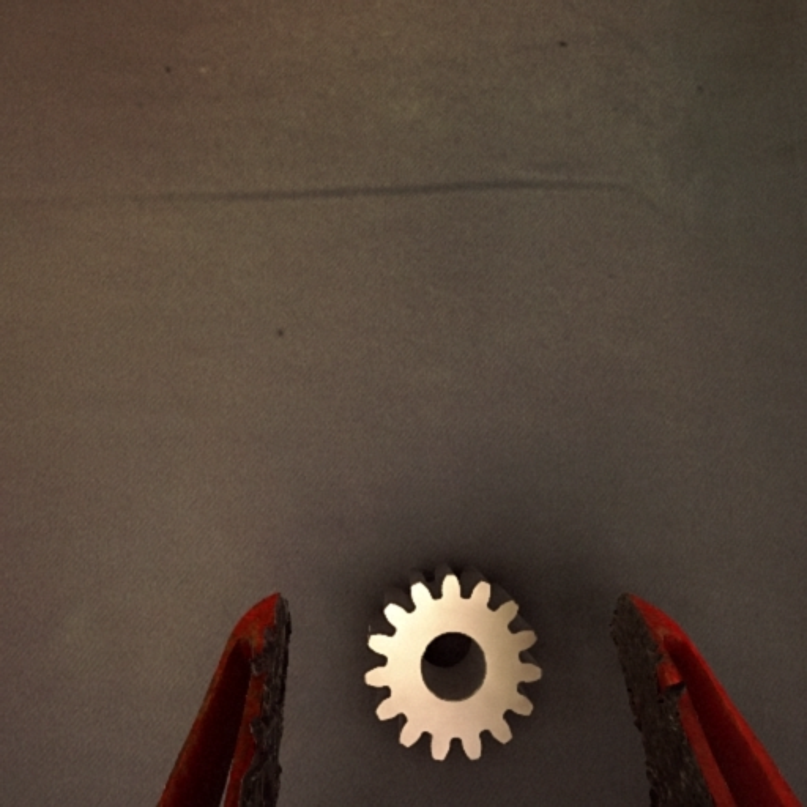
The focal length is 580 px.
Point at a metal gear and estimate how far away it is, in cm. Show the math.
Location: (476, 615)
Edge pixels: (367, 654), (542, 670)
Size in pixels = √((542 − 367)² + (670 − 654)²) = 176 px
Physical size ≈ 4.4 cm
Distance from the camera = focal length × physical size ÷ size in pixels = 580 × 4.4 ÷ 176 = 14.5 cm
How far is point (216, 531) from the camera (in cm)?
16.5
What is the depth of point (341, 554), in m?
0.165
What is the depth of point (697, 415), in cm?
17.3
